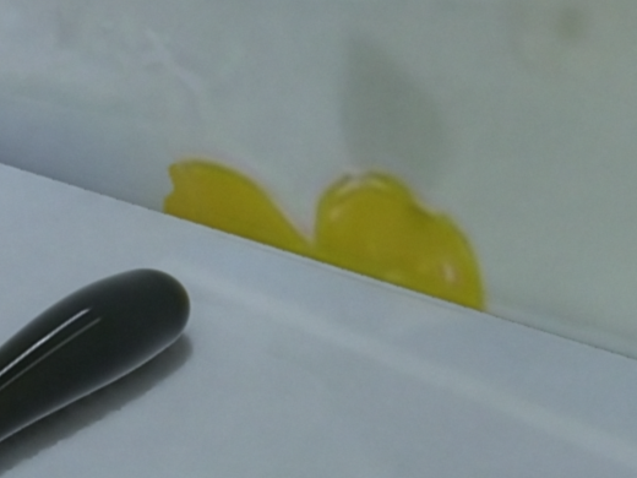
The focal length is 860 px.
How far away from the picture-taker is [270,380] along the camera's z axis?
0.410 metres

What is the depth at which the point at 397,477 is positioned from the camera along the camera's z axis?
361 mm

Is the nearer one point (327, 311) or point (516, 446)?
point (516, 446)

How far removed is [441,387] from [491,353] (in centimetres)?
4.6

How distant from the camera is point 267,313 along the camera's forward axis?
464 millimetres

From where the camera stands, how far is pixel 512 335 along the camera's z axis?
0.474 m

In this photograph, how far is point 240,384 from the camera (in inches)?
15.91

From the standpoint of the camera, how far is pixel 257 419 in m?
0.383

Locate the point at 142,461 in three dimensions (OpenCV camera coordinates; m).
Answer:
(-0.071, 0.089, 0.349)

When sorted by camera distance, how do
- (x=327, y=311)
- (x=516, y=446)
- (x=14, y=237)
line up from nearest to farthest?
(x=516, y=446) → (x=327, y=311) → (x=14, y=237)

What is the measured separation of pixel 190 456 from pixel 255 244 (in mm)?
199

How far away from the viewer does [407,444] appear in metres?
0.381

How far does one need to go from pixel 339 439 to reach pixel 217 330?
9.6 centimetres

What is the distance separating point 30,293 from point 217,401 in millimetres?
132

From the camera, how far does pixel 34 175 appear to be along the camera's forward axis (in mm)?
594

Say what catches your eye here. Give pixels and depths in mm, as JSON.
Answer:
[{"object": "eggplant", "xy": [86, 362], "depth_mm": 358}]

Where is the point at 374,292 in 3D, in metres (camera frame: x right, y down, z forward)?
(0.031, 0.030, 0.499)

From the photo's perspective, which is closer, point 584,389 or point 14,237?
point 584,389
